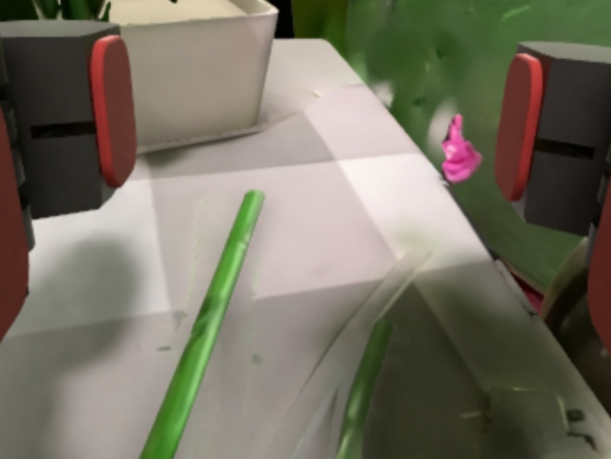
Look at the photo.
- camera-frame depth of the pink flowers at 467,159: 0.533 meters.
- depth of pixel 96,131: 0.135 meters.
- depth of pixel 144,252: 0.211 meters.
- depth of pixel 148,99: 0.255 meters.
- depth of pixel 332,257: 0.213 meters.
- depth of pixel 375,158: 0.271 meters.
